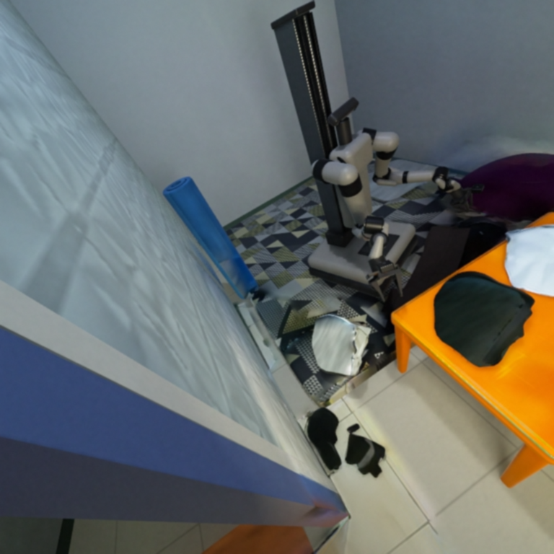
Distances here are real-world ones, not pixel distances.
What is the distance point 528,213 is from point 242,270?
1611mm

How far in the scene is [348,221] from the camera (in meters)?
1.318

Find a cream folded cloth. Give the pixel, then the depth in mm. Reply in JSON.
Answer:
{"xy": [343, 336], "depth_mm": 1177}

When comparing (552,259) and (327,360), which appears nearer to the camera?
(552,259)

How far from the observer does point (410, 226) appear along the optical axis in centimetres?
142.9

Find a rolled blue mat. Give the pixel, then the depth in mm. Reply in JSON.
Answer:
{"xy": [218, 247], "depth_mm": 1449}

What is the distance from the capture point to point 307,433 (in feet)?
3.650

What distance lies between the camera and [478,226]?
1405mm

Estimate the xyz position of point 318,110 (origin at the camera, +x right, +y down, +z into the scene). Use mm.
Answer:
(170, -686, 1040)

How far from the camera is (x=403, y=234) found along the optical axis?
1.405 m

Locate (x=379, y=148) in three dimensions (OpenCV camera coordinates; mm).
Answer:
(475, -596, 1178)

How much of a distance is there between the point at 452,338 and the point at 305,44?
1117 mm

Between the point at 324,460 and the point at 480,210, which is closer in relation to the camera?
the point at 324,460

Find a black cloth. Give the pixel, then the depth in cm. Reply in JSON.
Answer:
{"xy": [484, 307], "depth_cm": 77.2}

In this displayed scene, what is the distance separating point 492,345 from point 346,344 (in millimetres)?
534

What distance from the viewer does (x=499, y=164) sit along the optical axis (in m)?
1.494

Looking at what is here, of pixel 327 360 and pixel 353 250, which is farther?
pixel 353 250

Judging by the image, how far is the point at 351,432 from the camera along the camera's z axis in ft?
3.582

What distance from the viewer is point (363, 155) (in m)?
1.098

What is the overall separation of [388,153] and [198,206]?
95.1cm
